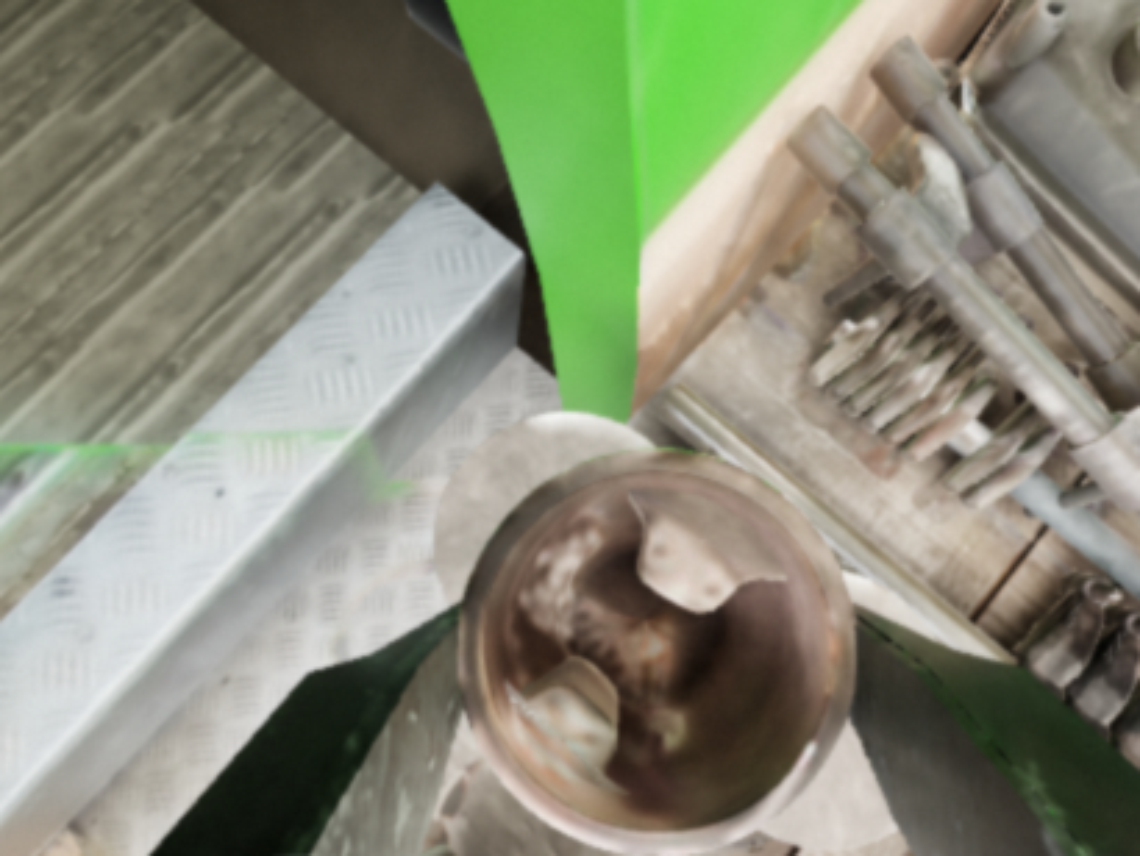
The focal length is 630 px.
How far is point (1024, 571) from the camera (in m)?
0.249
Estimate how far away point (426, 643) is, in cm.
7.8
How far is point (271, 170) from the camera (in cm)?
41.6
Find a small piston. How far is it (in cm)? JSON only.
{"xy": [688, 718], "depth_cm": 11.9}
